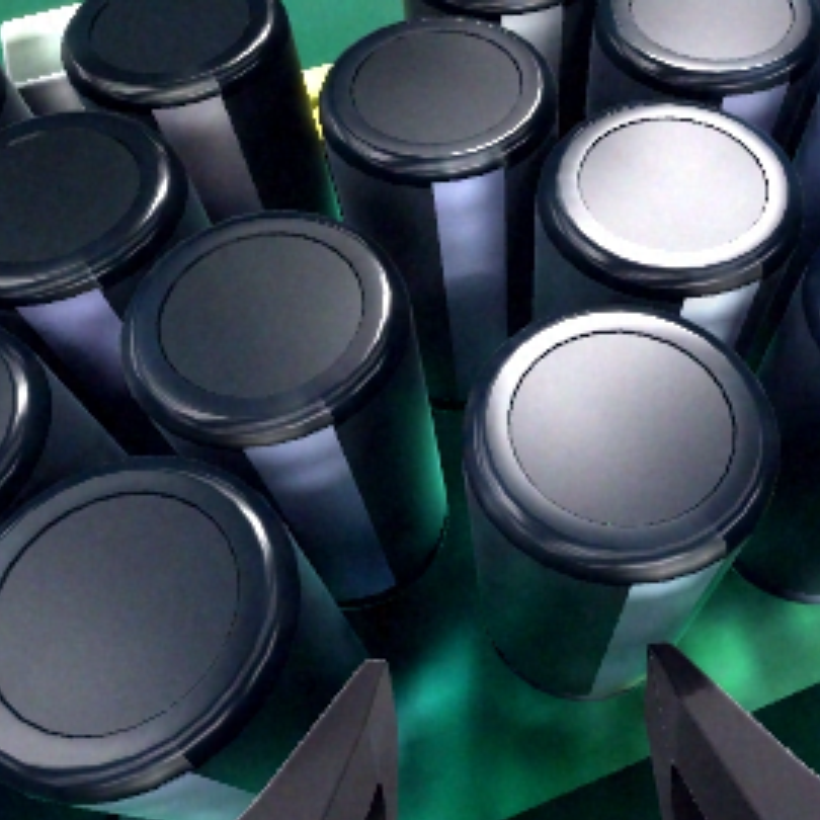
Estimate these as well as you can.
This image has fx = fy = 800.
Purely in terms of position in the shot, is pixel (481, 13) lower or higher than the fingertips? higher
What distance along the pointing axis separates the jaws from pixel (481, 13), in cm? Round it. 6 centimetres
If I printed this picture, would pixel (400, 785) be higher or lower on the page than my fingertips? lower
